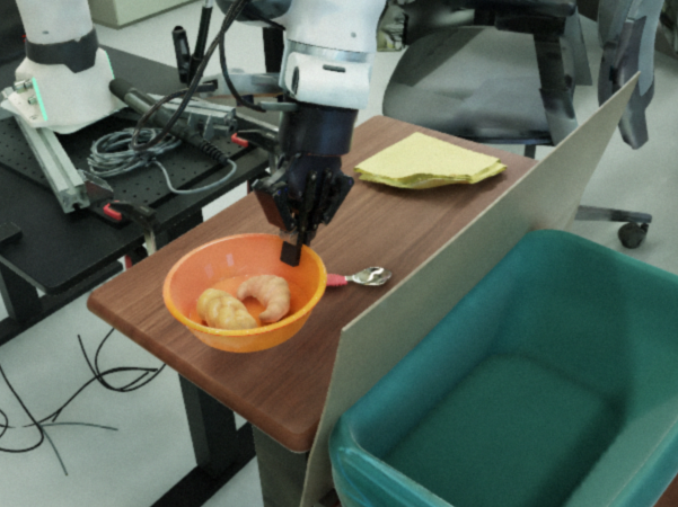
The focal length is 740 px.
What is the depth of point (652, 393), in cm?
78.2
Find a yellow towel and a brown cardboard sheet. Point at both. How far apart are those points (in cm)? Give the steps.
Yellow towel: at (414, 152), depth ≈ 108.2 cm
Brown cardboard sheet: at (431, 281), depth ≈ 66.1 cm
Difference in the image plane ≈ 16.2 cm
Depth difference = 108.2 − 66.1 = 42.1 cm
Straight-line distance = √(difference in the image plane² + depth difference²) = √(16.2² + 42.1²) = 45.1 cm
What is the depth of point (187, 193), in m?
1.09
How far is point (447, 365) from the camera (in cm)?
80.7
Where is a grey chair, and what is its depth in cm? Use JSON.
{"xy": [454, 68], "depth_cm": 190.9}
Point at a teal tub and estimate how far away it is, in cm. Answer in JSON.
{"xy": [518, 432], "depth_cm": 79.9}
